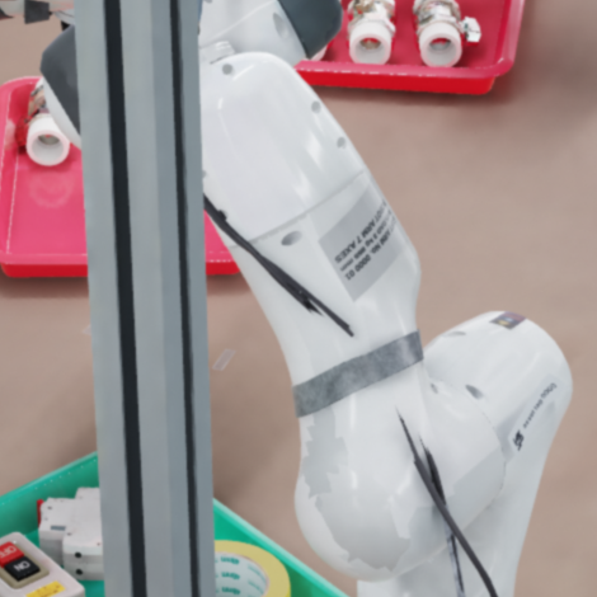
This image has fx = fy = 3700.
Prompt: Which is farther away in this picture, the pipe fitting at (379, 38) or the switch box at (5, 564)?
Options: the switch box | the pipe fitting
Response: the pipe fitting

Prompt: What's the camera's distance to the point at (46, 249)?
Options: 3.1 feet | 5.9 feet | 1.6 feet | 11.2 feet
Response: 11.2 feet

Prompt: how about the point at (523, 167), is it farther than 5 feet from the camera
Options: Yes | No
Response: Yes

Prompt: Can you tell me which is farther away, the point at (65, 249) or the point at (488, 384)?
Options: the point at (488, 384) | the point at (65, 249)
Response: the point at (65, 249)

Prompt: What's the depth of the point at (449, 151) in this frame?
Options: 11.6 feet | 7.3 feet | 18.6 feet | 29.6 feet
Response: 11.6 feet

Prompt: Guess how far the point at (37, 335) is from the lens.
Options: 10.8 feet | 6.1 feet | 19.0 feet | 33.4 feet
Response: 10.8 feet

